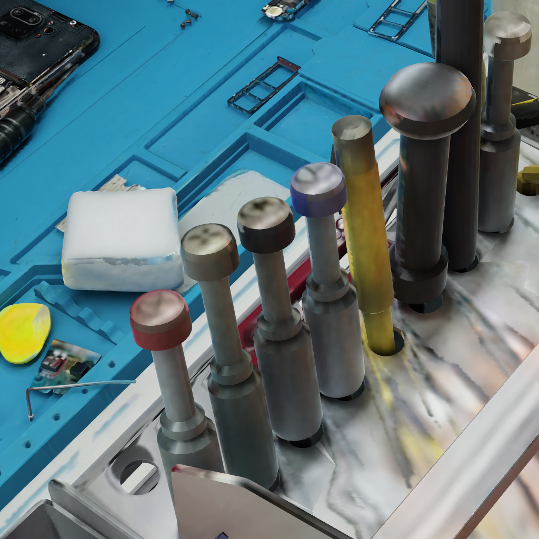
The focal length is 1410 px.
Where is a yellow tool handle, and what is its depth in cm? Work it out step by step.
Position in the image: (360, 239)
Edges: (345, 238), (386, 233)
Apparent size = sqrt((386 - 345)**2 + (238 - 233)**2) = 41 px
Physical size ~ 1.2 cm
Depth = focal length * physical size / apparent size = 1410 * 1.2 / 41 = 41.3 cm
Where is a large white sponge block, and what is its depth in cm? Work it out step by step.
Position in the image: (97, 251)
Edges: (63, 243), (180, 238)
Apparent size = sqrt((180 - 63)**2 + (243 - 238)**2) = 117 px
Physical size ~ 4.5 cm
Depth = focal length * physical size / apparent size = 1410 * 4.5 / 117 = 54.2 cm
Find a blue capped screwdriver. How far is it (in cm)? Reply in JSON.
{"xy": [323, 195], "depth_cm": 36.1}
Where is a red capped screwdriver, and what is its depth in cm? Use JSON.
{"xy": [163, 320], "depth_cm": 33.3}
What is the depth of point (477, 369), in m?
0.42
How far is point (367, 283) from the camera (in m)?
0.41
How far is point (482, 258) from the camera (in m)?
0.45
